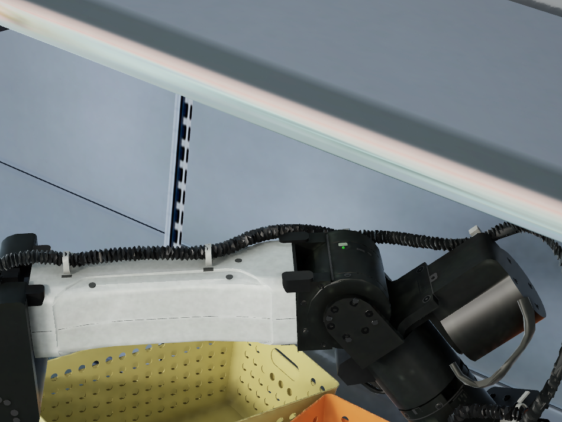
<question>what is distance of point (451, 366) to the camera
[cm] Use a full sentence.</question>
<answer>The distance from the camera to point (451, 366) comes out to 112.9 cm.</answer>
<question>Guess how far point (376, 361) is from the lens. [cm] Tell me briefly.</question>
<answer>Point (376, 361) has a depth from the camera of 113.3 cm.</answer>
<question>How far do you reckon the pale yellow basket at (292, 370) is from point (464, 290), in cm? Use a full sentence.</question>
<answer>The distance separating the pale yellow basket at (292, 370) and point (464, 290) is roughly 54.6 cm.</answer>
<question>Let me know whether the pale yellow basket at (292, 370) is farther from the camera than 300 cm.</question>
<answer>No.</answer>
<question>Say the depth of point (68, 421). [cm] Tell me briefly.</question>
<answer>The z-distance from the camera to point (68, 421) is 160.4 cm.</answer>
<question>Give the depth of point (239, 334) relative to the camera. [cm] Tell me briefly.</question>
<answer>The photo places point (239, 334) at a depth of 111.2 cm.</answer>
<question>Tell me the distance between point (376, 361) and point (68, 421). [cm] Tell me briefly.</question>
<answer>Going straight from point (376, 361) to point (68, 421) covers 55.4 cm.</answer>
